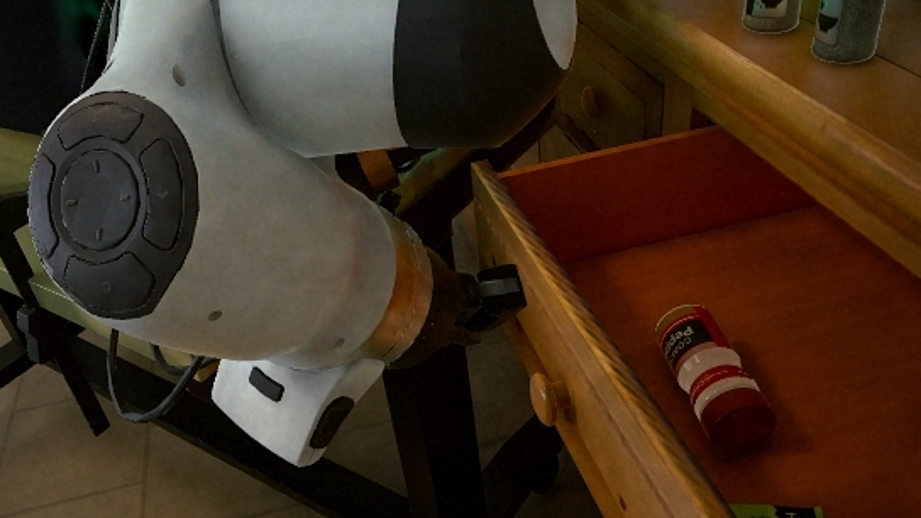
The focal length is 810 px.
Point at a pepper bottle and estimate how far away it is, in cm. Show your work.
Pixel: (715, 386)
Opposite edges: (669, 311), (755, 446)
Size in the image = √((755 − 669)² + (446 − 311)²) = 160 px
Actual size ≈ 13.5 cm
Depth = focal length × actual size ÷ size in the image = 810 × 13.5 ÷ 160 = 68.3 cm
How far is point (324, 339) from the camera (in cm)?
33.7
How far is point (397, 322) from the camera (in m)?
0.368
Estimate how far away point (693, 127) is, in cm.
83.7
